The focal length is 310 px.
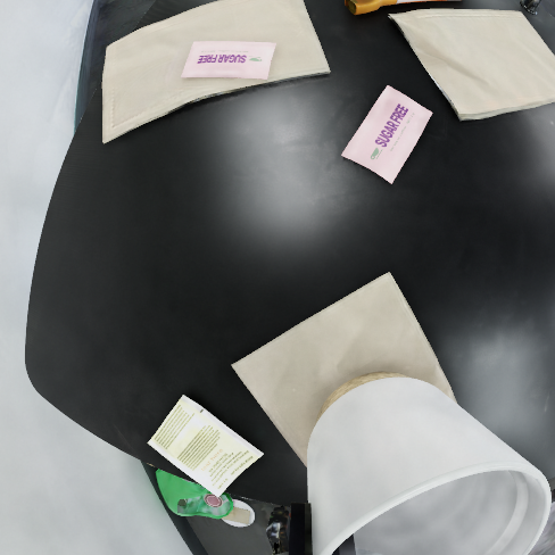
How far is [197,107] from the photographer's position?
18.1 centimetres

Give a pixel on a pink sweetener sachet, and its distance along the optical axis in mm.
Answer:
(228,59), 173 mm

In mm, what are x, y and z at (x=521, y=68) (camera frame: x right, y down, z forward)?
(192, -181, 154)

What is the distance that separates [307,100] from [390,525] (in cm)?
25.3

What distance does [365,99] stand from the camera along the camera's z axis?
17.0cm

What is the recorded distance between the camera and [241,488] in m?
0.181

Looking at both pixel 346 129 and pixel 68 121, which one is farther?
pixel 68 121

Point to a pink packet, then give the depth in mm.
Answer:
[397, 130], 165 mm

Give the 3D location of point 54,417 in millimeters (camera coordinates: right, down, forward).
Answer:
(-748, 431, 749)

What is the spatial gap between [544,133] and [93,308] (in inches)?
14.19

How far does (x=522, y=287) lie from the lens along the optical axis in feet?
0.527

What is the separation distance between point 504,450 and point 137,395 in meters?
0.209

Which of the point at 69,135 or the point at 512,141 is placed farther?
the point at 69,135

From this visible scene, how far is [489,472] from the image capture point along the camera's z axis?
0.293ft

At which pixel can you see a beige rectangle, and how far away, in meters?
[487,77], 0.158 meters

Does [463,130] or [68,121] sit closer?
[463,130]

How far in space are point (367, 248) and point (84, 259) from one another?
0.624 feet

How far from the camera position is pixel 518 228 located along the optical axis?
161 millimetres

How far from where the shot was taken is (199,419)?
0.588 feet

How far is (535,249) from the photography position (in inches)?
6.27
